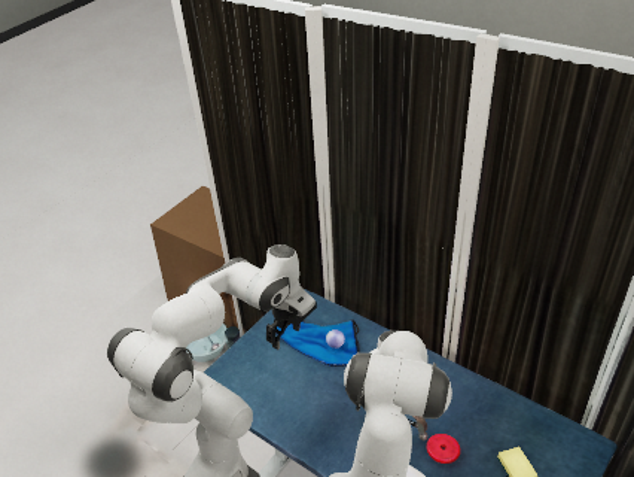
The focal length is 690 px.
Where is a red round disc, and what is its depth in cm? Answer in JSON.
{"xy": [451, 447], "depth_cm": 202.6}
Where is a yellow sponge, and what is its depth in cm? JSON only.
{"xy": [514, 464], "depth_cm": 195.6}
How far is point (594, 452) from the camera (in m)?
1.99
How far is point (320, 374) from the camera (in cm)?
229.3
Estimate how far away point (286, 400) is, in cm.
222.6
